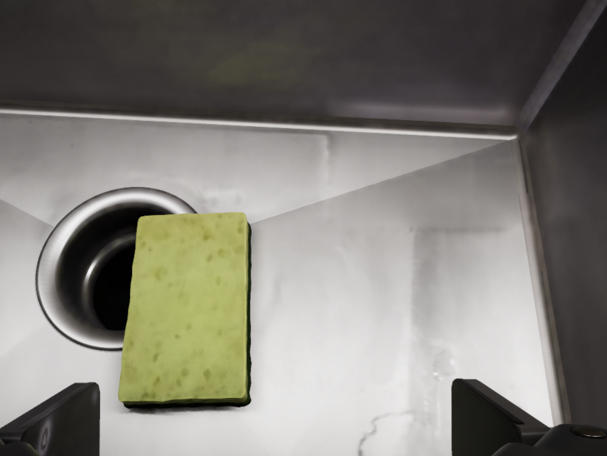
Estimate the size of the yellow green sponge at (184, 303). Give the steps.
Actual span ≈ 11.6 cm
Edge pixels: (184, 213), (184, 407)
Apparent span = 407 - 213 = 194 px
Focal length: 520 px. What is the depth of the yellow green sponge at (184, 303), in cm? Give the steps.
Distance = focal length · actual span / apparent span = 520 · 11.6 / 194 = 31.1 cm
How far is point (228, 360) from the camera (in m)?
0.29
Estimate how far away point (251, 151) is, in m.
0.37
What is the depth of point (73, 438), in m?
0.11
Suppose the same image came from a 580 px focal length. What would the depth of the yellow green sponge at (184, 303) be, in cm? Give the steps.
Distance = focal length · actual span / apparent span = 580 · 11.6 / 194 = 34.7 cm
